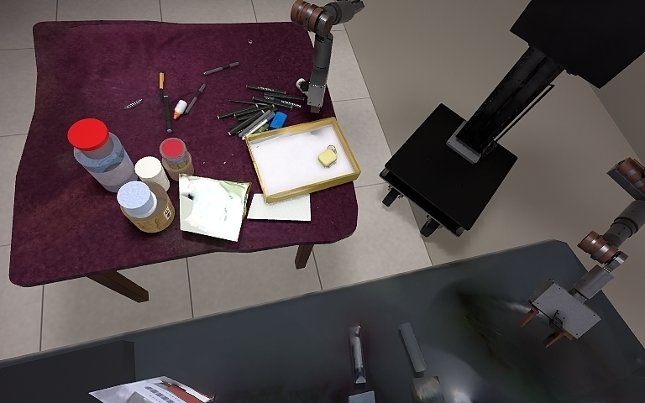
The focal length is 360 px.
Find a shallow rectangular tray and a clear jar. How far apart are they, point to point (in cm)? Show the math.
Shallow rectangular tray: pixel (283, 168), depth ≈ 114.2 cm
Clear jar: pixel (97, 153), depth ≈ 87.3 cm
Gap across the image ≈ 42.5 cm
Depth gap = 114.2 - 87.3 = 26.9 cm
Straight-line distance = sqrt(gap across the image^2 + depth gap^2) = sqrt(42.5^2 + 26.9^2) = 50.3 cm
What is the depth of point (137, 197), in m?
0.865
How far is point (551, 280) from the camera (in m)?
0.997
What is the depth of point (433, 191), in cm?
162.0
